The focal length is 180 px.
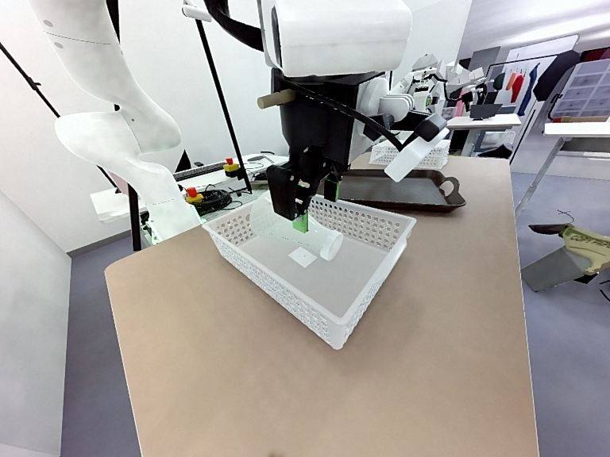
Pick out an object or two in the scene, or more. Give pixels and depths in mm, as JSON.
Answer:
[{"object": "keyboard", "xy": [207, 168], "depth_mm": 1313}, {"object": "white plastic basket", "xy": [334, 291], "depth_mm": 264}]

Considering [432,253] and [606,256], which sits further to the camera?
[606,256]

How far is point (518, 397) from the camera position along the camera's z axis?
15.8cm

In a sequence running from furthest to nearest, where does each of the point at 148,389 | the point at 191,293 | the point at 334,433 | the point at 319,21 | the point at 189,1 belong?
1. the point at 189,1
2. the point at 191,293
3. the point at 148,389
4. the point at 334,433
5. the point at 319,21

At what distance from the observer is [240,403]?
17.1cm

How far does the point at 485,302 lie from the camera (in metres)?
0.23

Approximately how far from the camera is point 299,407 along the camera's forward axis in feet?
0.54

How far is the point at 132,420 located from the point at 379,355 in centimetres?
132.3

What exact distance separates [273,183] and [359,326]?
0.644ft

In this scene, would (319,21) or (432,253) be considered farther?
(432,253)

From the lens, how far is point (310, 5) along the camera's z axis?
8.4 centimetres

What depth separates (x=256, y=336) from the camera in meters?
0.22

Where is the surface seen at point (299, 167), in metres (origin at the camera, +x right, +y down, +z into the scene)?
(-0.005, -0.062, 0.183)

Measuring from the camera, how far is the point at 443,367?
180 mm

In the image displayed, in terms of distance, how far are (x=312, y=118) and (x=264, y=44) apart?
0.195 ft

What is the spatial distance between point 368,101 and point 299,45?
0.07 m

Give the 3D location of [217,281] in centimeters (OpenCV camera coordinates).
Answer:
(-14.8, 8.9, 30.5)

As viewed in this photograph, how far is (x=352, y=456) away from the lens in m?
0.14
